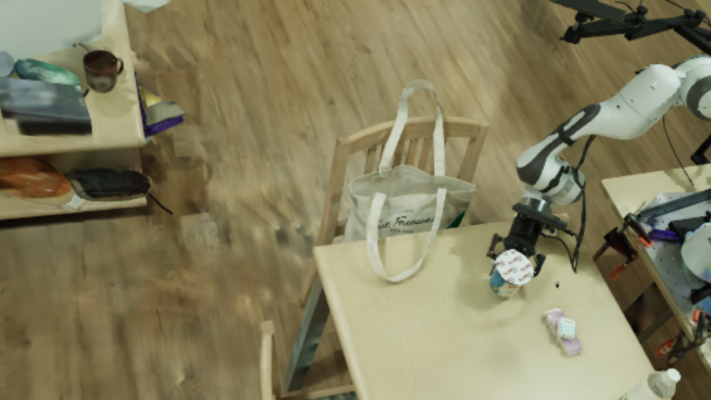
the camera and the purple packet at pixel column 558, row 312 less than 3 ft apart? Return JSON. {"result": false}
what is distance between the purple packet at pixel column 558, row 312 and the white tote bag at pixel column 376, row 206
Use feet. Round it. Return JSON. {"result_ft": 2}
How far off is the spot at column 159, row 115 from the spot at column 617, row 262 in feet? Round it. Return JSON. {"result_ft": 6}
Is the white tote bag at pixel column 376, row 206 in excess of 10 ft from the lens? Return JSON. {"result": false}
